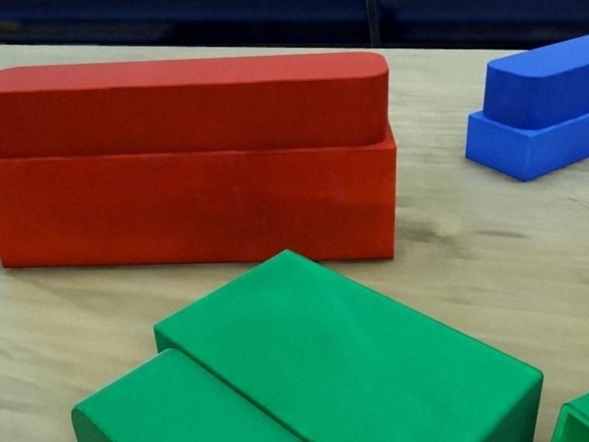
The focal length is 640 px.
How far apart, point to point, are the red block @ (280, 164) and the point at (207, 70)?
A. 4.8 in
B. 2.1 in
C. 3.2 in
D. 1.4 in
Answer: D
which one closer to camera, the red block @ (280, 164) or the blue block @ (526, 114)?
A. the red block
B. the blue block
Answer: A
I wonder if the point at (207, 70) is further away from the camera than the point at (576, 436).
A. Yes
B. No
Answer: A
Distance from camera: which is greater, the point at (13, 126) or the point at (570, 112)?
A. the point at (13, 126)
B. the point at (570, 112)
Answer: B
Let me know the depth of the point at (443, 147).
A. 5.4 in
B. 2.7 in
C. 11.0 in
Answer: C
